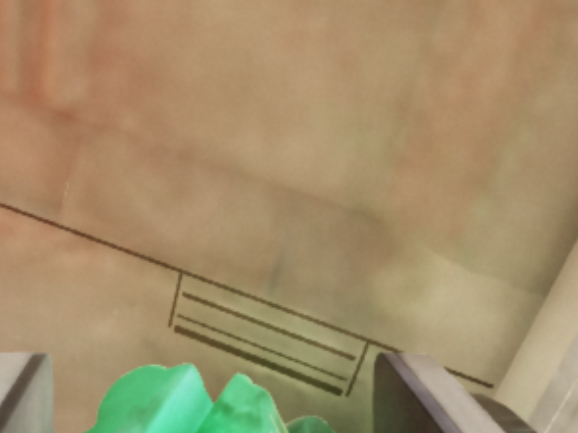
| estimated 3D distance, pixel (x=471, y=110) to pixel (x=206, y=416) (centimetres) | 5.7 |
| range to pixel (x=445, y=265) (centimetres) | 12.5 |
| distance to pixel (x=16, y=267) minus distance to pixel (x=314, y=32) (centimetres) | 2.8 |
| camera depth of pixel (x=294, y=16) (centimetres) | 11.8 |
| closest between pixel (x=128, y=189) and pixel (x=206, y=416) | pixel (x=206, y=416) |
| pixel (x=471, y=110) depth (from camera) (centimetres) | 11.5 |
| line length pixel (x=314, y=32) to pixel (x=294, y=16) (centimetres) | 0.4 |
